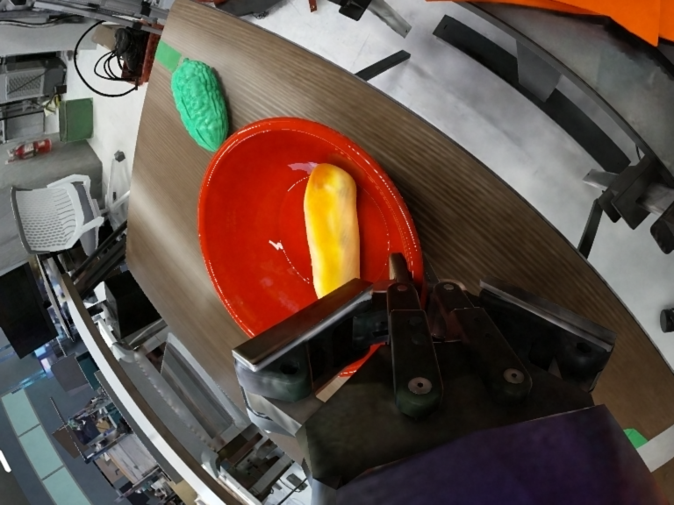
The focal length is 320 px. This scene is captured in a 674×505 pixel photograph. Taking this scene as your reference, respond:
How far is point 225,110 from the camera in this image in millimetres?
248

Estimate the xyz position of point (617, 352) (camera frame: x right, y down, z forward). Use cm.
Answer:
(18.7, 6.6, 15.2)

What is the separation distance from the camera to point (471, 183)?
17.8 centimetres

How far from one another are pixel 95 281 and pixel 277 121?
51.6 centimetres

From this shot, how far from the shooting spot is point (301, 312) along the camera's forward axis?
105 mm

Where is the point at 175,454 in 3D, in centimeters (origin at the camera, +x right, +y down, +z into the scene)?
(-19.6, 24.5, 30.5)

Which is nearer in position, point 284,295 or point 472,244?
point 472,244

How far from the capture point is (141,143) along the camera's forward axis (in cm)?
35.4

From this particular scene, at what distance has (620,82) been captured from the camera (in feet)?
0.316

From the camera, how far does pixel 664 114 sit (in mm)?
87

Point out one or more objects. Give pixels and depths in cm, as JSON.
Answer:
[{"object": "yellow bread roll", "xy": [332, 269], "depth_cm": 19.7}, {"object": "green toy bitter gourd", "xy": [203, 117], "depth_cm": 23.3}]

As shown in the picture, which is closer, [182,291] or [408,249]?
[408,249]

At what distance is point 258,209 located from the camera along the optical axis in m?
0.232

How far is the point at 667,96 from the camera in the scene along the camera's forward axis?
8.3cm

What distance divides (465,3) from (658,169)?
0.441 feet

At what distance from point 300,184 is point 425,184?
8.4 cm

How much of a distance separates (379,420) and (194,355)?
0.463 m

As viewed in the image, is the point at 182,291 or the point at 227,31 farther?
the point at 182,291
